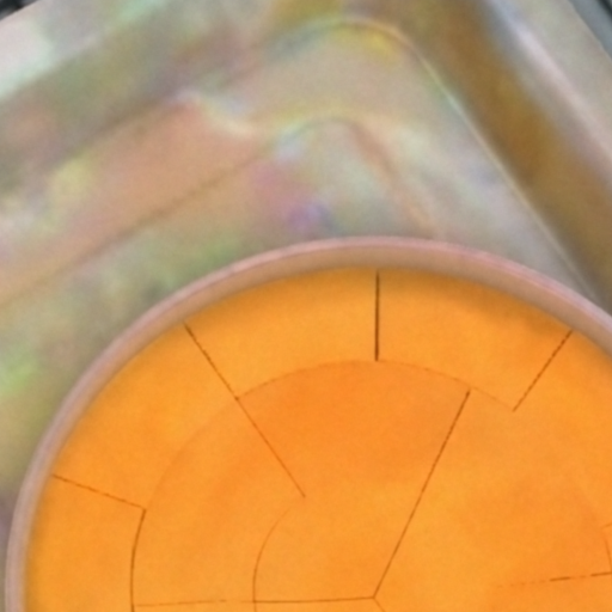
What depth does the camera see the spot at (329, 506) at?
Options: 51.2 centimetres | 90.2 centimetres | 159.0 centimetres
51.2 centimetres
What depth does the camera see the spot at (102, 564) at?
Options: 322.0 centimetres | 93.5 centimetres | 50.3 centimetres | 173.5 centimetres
50.3 centimetres
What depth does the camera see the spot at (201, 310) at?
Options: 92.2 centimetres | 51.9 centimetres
51.9 centimetres
